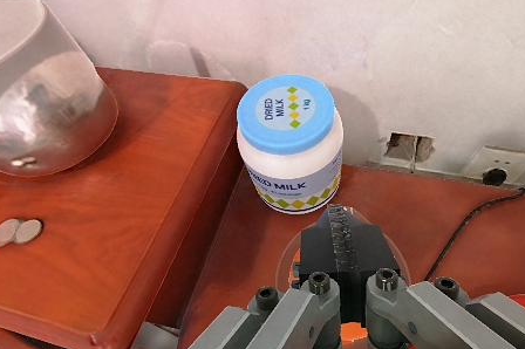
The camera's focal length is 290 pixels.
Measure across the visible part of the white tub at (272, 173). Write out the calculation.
Physical size ≈ 12.5 cm
Opposite edges: (248, 172), (342, 157)
Size in pixels = √((342 − 248)² + (172 − 157)²) = 95 px
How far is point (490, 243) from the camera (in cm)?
40.5
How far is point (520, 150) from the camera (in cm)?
46.3
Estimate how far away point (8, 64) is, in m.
0.24
